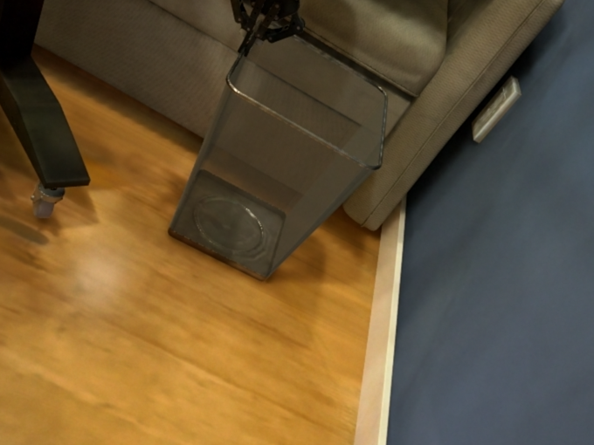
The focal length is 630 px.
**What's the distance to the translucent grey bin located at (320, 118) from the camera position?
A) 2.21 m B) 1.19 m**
B

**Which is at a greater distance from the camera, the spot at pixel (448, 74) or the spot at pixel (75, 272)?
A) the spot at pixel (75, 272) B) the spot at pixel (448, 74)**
B

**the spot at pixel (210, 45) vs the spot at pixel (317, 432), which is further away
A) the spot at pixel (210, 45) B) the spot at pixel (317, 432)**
A

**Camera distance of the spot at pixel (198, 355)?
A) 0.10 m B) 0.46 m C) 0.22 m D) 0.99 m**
D

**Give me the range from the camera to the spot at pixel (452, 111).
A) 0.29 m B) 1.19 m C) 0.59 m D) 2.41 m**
B

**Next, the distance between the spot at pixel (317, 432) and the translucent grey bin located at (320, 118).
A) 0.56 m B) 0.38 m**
A

